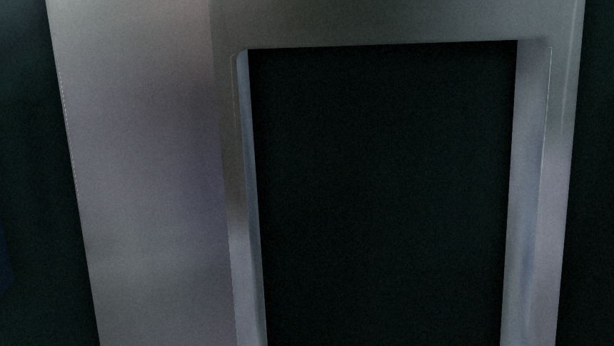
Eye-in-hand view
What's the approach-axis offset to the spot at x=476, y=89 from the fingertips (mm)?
Roughly 16 mm.
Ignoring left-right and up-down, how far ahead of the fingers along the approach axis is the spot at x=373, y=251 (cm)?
Roughly 1.4 cm.
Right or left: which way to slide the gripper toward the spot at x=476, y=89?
Right.
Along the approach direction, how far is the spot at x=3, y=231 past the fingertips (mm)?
Roughly 15 mm.
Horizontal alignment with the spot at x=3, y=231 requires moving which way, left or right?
Left.
